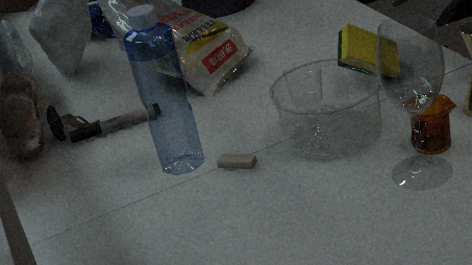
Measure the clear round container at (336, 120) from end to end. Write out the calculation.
Physical span: about 13.7 cm
Opposite edges: (279, 120), (379, 96)
Apparent span = sqrt((379 - 279)^2 + (120 - 96)^2) = 103 px
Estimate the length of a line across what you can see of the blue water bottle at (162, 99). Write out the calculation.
Physical span: about 5.9 cm
Opposite edges: (142, 105), (187, 93)
Apparent span = sqrt((187 - 142)^2 + (105 - 93)^2) = 47 px
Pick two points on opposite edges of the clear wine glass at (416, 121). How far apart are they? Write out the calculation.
Physical span: about 21.4 cm
Opposite edges: (404, 14), (425, 189)
Apparent span = sqrt((425 - 404)^2 + (189 - 14)^2) = 176 px
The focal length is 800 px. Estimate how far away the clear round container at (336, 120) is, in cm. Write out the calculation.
Distance from the camera = focal length * physical span / apparent span = 800 * 13.7 / 103 = 106.4 cm
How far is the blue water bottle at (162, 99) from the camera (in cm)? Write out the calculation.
Distance from the camera = focal length * physical span / apparent span = 800 * 5.9 / 47 = 100.4 cm
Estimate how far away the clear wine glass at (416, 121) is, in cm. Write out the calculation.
Distance from the camera = focal length * physical span / apparent span = 800 * 21.4 / 176 = 97.3 cm
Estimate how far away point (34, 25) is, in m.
1.335
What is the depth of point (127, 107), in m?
1.278
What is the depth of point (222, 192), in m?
1.030
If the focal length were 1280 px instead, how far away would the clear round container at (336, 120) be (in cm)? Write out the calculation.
Distance from the camera = focal length * physical span / apparent span = 1280 * 13.7 / 103 = 170.3 cm
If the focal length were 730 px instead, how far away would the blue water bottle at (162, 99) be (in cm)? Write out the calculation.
Distance from the camera = focal length * physical span / apparent span = 730 * 5.9 / 47 = 91.6 cm
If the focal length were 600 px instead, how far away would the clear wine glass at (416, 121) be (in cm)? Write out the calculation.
Distance from the camera = focal length * physical span / apparent span = 600 * 21.4 / 176 = 73.0 cm
